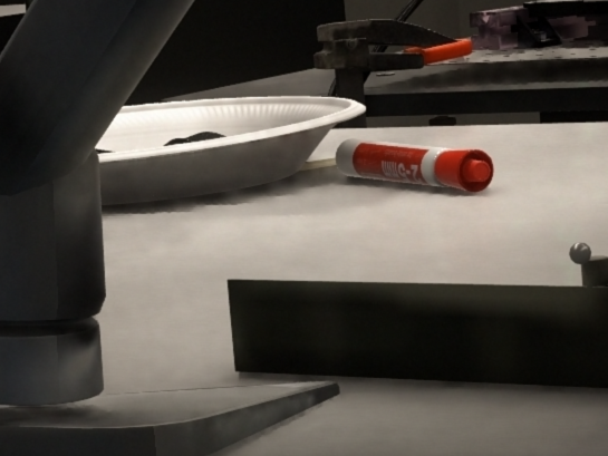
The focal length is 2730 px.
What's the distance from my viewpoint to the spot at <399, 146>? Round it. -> 124 cm
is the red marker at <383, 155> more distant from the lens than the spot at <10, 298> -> Yes
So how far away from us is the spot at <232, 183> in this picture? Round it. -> 127 cm
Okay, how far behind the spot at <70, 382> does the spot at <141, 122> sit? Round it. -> 73 cm
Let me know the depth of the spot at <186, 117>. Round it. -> 142 cm
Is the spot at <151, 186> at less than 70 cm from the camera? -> No
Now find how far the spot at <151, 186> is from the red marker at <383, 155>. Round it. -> 11 cm
